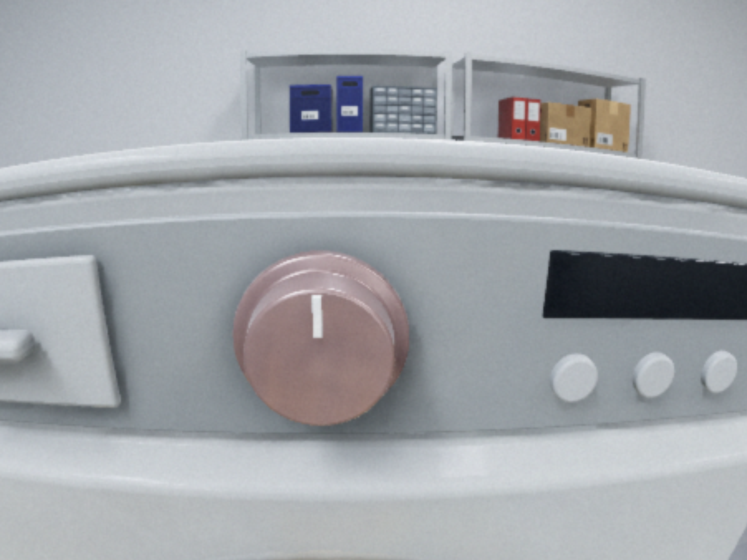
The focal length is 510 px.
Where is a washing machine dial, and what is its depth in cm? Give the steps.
Pixel: (305, 318)
Opposite edges: (259, 397), (382, 274)
Size in pixels = sqrt((382 - 259)^2 + (397 - 274)^2) = 174 px
True size ≈ 4.6 cm
Depth = focal length * true size / size in pixels = 510 * 4.6 / 174 = 13.5 cm
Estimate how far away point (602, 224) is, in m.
0.133
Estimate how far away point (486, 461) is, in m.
0.157
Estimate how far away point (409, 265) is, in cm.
13.8
